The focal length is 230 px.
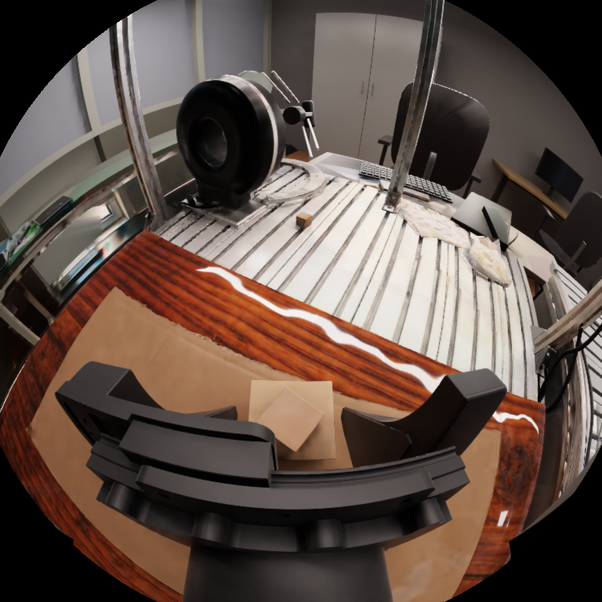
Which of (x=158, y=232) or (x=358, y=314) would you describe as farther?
(x=158, y=232)

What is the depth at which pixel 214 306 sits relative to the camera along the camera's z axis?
0.918ft

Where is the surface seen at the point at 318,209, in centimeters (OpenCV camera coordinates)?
(3.5, -17.9, 42.5)

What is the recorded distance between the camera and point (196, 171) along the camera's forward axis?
37.8 cm

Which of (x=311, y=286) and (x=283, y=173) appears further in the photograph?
(x=283, y=173)

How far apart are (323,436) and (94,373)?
5.51 inches

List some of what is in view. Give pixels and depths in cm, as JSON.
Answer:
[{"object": "crumpled white sheet", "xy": [444, 227], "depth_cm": 41.9}, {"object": "crumpled white mound", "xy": [489, 261], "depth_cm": 34.0}, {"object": "small block", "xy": [283, 415], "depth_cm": 12.1}]

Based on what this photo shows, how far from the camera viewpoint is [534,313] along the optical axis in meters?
0.290

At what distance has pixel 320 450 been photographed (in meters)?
0.132

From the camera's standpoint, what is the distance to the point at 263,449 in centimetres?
3.3

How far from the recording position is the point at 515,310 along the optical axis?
0.962 ft

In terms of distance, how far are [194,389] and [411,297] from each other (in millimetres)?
299

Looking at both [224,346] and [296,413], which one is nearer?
[296,413]

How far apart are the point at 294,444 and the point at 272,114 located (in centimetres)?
39.7

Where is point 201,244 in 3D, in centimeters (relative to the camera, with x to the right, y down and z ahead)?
(-16.7, -9.6, 35.5)

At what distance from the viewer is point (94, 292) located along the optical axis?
284 millimetres

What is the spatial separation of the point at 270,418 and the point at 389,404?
15.0cm

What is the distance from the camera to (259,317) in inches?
10.72
